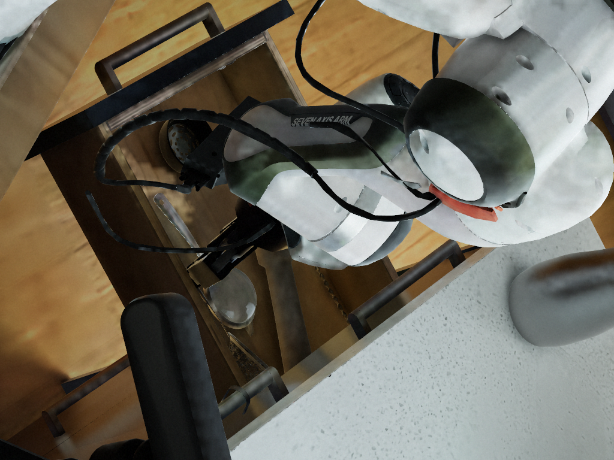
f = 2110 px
Q: Now determine: the spot at pixel [303, 72] or the strainer at [250, 356], which is farther from the camera?
A: strainer at [250, 356]
Q: Along the viewing direction, how far away is the spot at pixel [520, 187]? (in metres)
A: 1.54
Q: Please tell me the depth of the spot at pixel [120, 409] as seen from the camera. (in metres)
A: 2.40
Q: What's the range from the camera to the spot at pixel [81, 109]? (in metres)
A: 2.14
Q: Tell me the distance from the camera to the spot at pixel [117, 345]. (in metres)
A: 2.89
Q: Tell me how far into the scene the spot at pixel [264, 45] sits, measured from the camera. (in metres)
A: 2.25
Q: How far does the camera sit from the spot at pixel [594, 100]? (in metres)
A: 1.56
Q: The spot at pixel [117, 345] and the strainer at [250, 356]: distance? (in metres)
A: 0.77
